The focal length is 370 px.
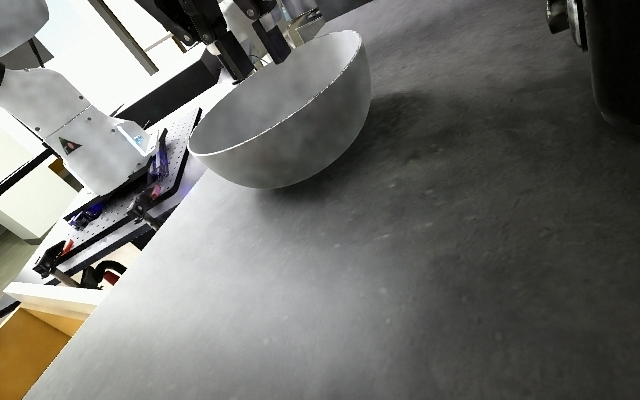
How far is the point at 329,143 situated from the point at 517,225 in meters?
0.136

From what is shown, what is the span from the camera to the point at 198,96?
3.980ft

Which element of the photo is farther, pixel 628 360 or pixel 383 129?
pixel 383 129

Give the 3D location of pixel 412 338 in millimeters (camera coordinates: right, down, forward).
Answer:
(41, 61, 163)

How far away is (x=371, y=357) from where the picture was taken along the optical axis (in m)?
0.166

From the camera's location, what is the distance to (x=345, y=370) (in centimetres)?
16.8

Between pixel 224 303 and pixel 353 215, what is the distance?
104mm

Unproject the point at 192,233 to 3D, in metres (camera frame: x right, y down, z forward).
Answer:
(-0.119, 0.031, 0.344)

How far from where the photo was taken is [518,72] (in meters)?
0.268

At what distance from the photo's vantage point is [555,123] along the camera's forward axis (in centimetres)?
21.3

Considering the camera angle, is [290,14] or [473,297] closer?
[473,297]

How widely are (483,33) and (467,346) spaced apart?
0.299 metres

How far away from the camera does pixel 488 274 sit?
0.167 m

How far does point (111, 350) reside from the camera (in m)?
0.273

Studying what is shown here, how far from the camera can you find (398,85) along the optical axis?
13.78 inches

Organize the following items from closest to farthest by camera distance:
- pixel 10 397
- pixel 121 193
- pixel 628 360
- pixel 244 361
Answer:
pixel 628 360, pixel 244 361, pixel 10 397, pixel 121 193

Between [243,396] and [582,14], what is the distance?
0.254 meters

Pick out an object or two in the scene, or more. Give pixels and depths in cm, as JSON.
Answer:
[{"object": "white bowl", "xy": [272, 106], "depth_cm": 39.3}]
